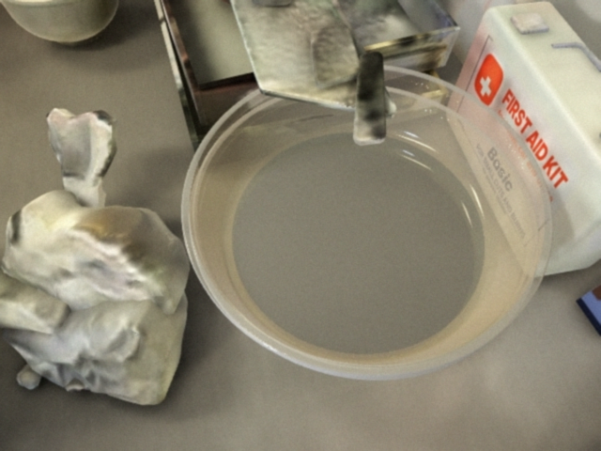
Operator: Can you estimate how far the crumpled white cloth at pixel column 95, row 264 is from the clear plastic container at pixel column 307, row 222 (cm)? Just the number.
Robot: 16.7
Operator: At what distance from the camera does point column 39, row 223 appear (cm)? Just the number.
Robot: 30.6
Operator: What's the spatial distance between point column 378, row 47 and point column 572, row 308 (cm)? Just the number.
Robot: 28.0
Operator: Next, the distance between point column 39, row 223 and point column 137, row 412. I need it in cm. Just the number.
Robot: 15.1
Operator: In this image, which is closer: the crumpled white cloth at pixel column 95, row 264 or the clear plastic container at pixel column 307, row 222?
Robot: crumpled white cloth
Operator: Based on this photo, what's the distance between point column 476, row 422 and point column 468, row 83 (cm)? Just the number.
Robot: 29.1
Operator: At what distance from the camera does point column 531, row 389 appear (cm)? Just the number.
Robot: 31.8
